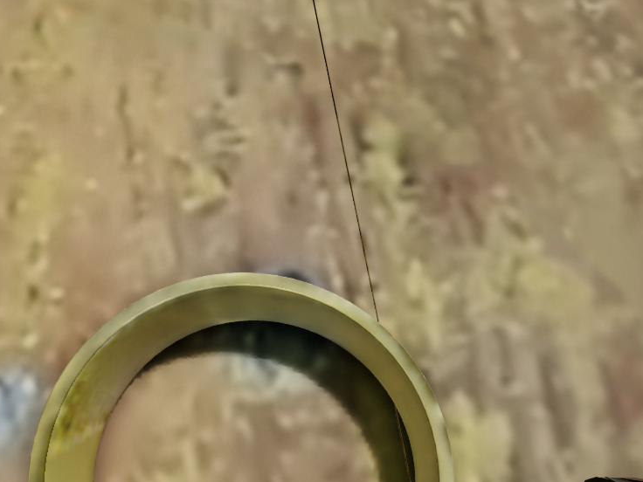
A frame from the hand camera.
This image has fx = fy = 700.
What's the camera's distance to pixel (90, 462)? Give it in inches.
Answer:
Around 3.9 inches
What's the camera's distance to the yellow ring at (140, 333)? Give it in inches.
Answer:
Around 3.8 inches
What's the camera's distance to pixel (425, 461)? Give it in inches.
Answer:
Around 3.7 inches
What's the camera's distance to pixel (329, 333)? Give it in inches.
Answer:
Around 4.1 inches
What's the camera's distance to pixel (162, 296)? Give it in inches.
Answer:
Around 3.6 inches
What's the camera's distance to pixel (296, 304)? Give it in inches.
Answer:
Around 3.8 inches
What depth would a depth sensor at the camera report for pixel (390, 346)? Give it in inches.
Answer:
Around 3.6 inches
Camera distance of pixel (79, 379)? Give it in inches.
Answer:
Around 3.5 inches
